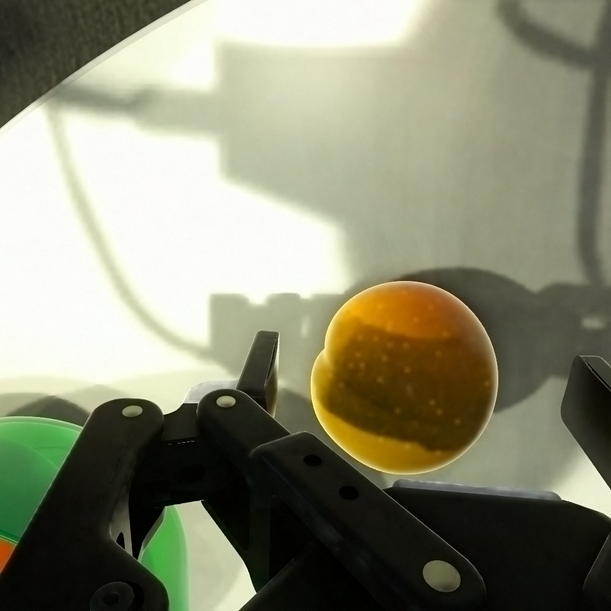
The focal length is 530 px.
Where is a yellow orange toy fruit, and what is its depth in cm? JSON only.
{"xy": [433, 363], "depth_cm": 14.5}
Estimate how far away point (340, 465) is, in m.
0.088
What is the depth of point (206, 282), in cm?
19.4
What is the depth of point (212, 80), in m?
0.168
